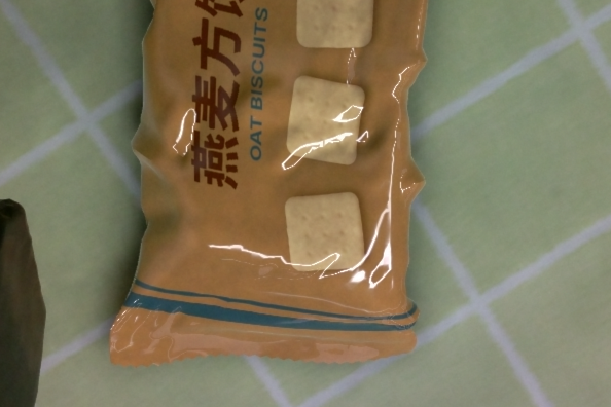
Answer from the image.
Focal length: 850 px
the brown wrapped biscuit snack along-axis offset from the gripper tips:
0.066 metres
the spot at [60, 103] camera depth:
0.174 metres
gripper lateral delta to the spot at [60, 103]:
left 0.050 metres
